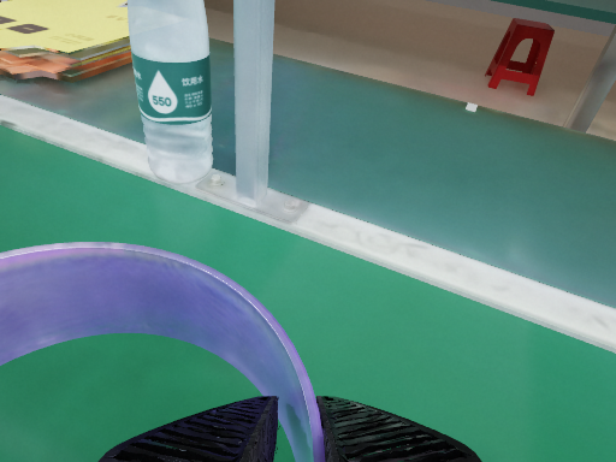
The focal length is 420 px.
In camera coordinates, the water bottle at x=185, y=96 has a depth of fourteen inches.
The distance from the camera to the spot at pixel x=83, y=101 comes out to twenty-one inches.
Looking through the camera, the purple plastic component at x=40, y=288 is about five inches away.
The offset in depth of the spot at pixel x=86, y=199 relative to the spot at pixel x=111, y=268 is ten inches.
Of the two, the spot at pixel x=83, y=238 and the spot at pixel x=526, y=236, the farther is the spot at pixel x=526, y=236.
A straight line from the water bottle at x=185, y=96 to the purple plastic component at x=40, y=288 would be eleven inches long.
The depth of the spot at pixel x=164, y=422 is nine inches.
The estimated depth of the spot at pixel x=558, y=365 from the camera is twelve inches.
